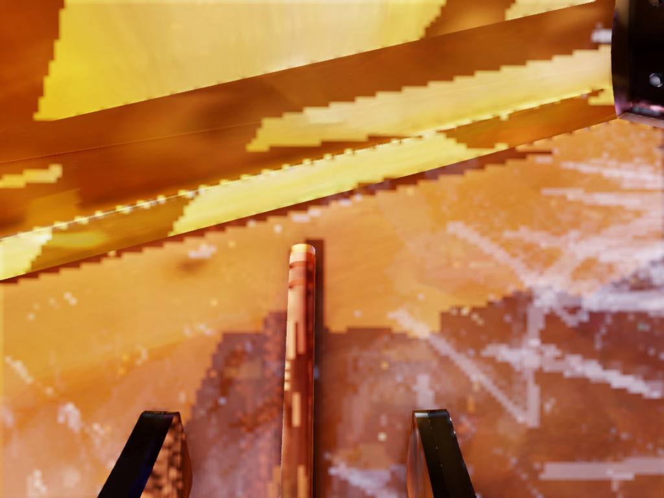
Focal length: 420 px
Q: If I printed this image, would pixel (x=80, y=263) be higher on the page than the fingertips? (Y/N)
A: Y
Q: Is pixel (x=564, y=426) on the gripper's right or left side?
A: right
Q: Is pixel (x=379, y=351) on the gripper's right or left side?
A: right
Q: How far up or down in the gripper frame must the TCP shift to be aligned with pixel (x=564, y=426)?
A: down by 20 mm
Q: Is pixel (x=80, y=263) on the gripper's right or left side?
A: left
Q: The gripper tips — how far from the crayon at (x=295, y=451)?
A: 20 mm
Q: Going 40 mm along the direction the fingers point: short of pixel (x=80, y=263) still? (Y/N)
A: Y
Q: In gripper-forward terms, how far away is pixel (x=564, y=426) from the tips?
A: 20 mm
